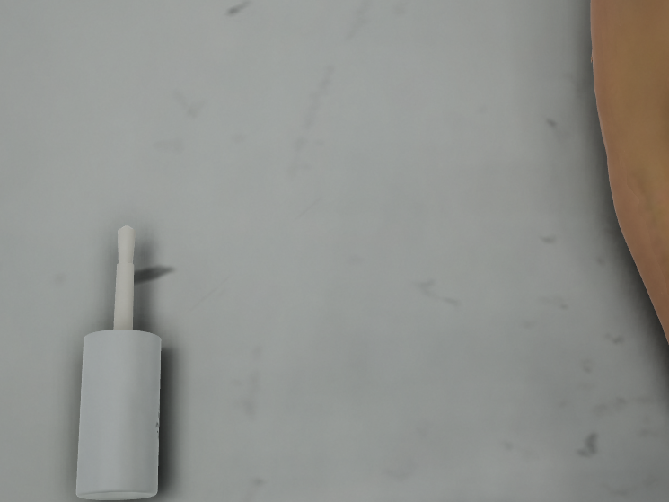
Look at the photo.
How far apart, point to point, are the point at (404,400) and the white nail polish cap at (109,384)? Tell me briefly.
~5.9 centimeters

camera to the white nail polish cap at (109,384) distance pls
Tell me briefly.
About 19.8 centimeters from the camera.

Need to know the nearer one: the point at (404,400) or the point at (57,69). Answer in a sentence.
The point at (404,400) is closer to the camera.

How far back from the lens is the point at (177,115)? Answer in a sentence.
The depth is 23.5 centimeters.

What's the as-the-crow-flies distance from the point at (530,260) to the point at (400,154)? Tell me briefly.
3.8 centimeters

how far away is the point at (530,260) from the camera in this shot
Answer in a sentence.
The point at (530,260) sits about 21.4 centimeters away.

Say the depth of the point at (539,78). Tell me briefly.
Somewhere near 22.9 centimeters.

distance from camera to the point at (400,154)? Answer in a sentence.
The camera is 22.6 centimeters from the point at (400,154).

